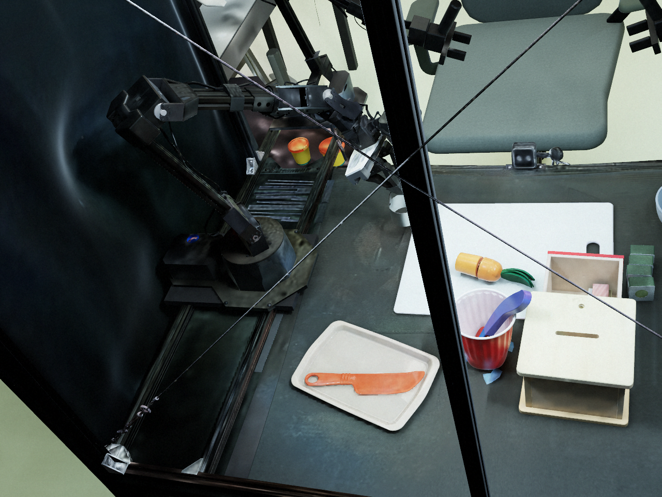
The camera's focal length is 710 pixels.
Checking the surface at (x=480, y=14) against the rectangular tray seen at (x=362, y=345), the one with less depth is the rectangular tray seen at (x=362, y=345).
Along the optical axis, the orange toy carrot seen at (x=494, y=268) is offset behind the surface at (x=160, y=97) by 185 mm.
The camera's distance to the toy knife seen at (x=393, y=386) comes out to 1152 mm.
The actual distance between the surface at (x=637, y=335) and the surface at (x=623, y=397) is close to 174 mm.
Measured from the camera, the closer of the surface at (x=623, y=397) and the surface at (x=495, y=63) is the surface at (x=623, y=397).
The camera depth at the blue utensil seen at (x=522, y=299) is 1022 mm.
